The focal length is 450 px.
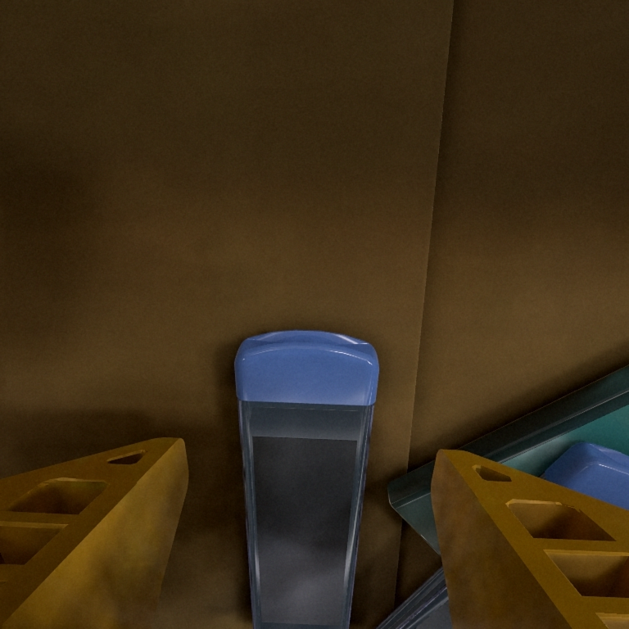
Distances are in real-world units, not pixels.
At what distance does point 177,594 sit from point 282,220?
13.1 centimetres

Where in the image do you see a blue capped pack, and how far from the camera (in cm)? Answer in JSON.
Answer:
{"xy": [287, 531], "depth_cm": 11.8}

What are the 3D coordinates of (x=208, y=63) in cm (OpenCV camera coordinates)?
(-1.8, -4.2, 7.5)

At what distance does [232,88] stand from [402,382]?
71 millimetres

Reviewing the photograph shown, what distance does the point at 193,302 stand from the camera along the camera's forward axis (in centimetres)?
9.6

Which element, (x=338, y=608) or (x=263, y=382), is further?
(x=338, y=608)

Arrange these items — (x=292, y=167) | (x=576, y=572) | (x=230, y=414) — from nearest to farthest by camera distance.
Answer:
(x=576, y=572) → (x=292, y=167) → (x=230, y=414)

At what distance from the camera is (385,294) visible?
94 millimetres

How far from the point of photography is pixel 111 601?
2.64 inches

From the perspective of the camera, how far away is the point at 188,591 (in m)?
0.146

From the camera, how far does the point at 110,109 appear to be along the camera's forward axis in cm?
7.9

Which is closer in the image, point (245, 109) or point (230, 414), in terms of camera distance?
point (245, 109)

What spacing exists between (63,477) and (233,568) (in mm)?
85

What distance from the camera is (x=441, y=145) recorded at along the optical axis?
0.273 ft

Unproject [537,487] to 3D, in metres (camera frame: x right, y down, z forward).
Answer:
(0.038, 0.029, 0.076)

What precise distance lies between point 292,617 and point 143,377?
0.090 m

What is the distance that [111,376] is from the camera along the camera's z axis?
10.6 centimetres

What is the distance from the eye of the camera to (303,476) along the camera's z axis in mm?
108
